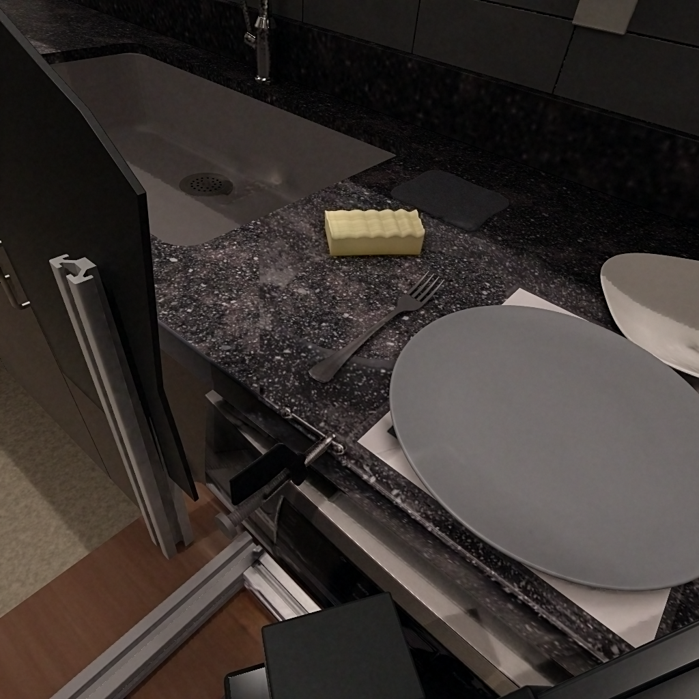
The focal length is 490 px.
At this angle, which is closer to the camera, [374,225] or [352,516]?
[352,516]

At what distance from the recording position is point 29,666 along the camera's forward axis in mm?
273

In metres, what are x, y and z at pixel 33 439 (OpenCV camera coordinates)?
(-0.890, 0.252, 1.386)

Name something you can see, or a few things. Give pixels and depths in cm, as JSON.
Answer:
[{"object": "silver fork", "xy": [331, 368], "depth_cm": 42.0}, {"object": "grey cloth", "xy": [435, 189], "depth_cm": 68.8}, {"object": "yellow sponge", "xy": [390, 241], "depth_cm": 54.6}, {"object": "grey plate", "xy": [590, 412], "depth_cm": 40.4}]

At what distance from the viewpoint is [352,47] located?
2.866 ft

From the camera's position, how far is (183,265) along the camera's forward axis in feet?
1.691

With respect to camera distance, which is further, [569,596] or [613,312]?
[613,312]

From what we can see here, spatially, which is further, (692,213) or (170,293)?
(692,213)

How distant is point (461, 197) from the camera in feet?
2.217

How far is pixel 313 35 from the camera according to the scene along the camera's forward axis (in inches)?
35.91

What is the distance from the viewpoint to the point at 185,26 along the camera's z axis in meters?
1.112

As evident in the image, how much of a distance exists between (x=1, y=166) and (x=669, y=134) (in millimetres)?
746

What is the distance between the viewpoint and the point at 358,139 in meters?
0.855

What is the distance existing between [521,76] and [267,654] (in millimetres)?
818

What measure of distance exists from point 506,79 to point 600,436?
0.603m

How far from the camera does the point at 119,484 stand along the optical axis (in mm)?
1162

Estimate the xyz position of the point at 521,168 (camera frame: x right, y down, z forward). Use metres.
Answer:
(0.271, -0.284, 0.774)

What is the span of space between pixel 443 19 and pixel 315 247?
1.584 ft
